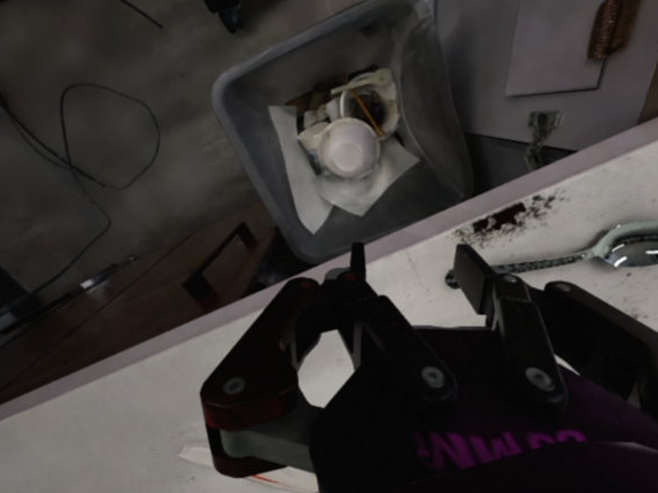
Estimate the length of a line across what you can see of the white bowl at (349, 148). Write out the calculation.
Physical size ≈ 13.9 cm
Edge pixels: (336, 173), (362, 120)
Size in the image = √((362 - 336)² + (173 - 120)²) = 59 px
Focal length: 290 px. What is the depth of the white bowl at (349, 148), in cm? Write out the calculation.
Depth = focal length × physical size / size in the image = 290 × 13.9 / 59 = 68.3 cm
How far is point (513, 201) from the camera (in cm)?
23.2
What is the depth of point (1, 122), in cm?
100.4
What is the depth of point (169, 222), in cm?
114.7
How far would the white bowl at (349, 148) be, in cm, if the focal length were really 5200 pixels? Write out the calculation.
Depth = focal length × physical size / size in the image = 5200 × 13.9 / 59 = 1225.1 cm
